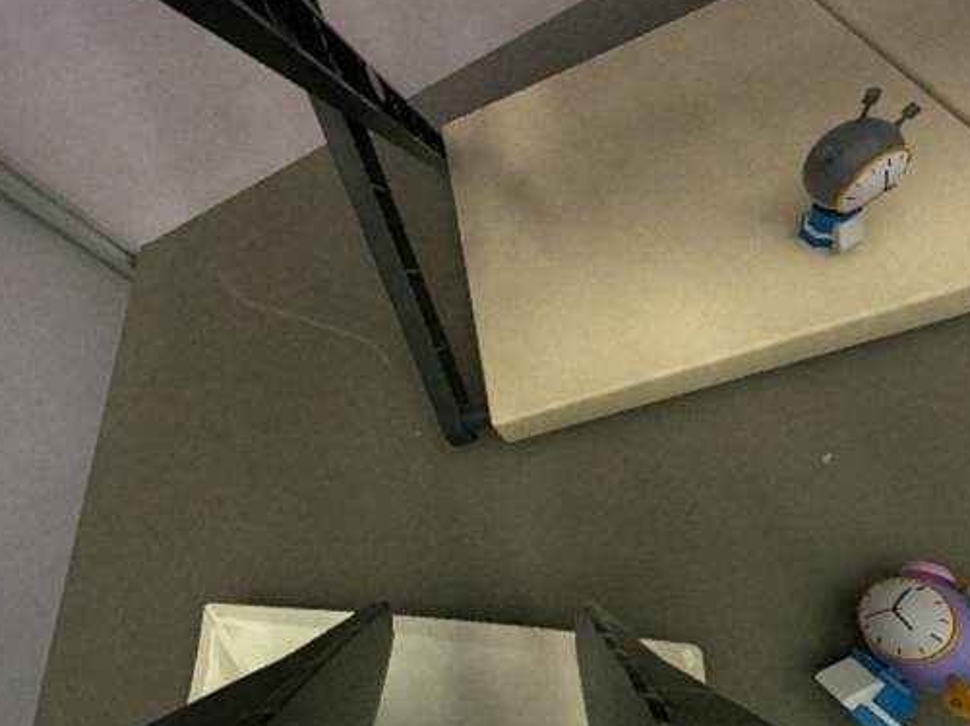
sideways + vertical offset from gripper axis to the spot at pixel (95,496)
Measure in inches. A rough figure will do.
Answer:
10 inches left; 4 inches down
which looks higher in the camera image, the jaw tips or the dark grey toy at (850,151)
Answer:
the dark grey toy at (850,151)
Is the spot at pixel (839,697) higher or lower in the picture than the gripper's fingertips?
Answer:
lower
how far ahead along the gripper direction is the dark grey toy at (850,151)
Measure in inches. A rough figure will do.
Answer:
approx. 4 inches
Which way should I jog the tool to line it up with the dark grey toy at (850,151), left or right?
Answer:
right
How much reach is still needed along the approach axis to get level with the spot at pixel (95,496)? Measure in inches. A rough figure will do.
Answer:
approx. 6 inches
